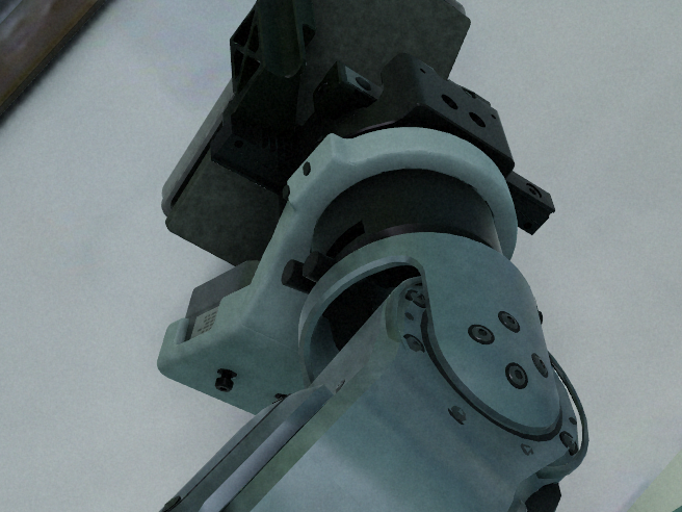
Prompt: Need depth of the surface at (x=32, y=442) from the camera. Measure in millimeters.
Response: 540

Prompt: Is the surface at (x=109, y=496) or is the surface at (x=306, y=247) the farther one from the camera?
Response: surface at (x=109, y=496)

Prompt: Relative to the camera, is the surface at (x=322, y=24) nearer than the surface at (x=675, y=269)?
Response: Yes

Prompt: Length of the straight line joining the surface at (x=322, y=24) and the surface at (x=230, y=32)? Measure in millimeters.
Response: 144

